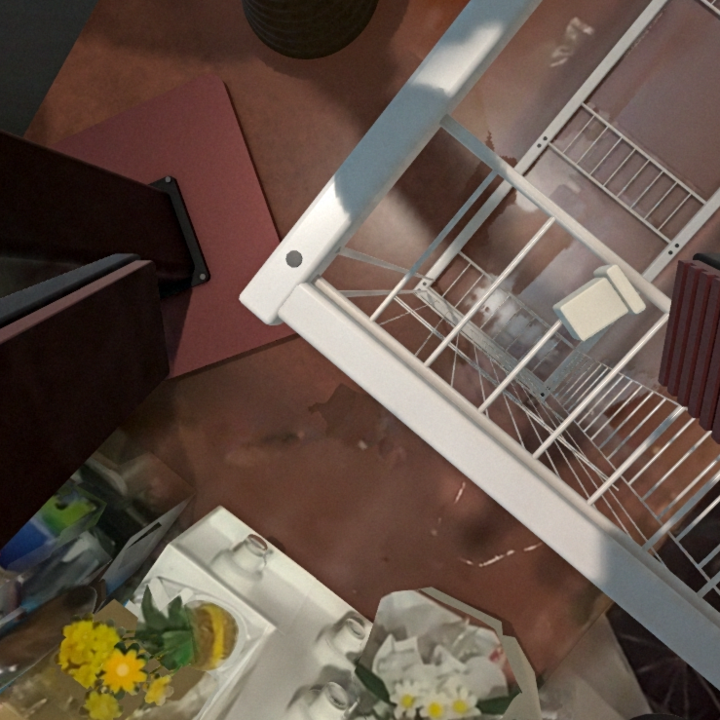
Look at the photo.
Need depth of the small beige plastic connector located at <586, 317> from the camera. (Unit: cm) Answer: 21.4 cm
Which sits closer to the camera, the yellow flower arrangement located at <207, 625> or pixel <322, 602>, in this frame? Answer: the yellow flower arrangement located at <207, 625>
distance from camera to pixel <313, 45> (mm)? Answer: 1030 mm
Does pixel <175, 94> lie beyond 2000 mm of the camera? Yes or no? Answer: no
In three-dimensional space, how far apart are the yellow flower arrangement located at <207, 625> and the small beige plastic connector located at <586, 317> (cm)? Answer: 83.1 cm
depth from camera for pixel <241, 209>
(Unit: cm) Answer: 107.6 cm
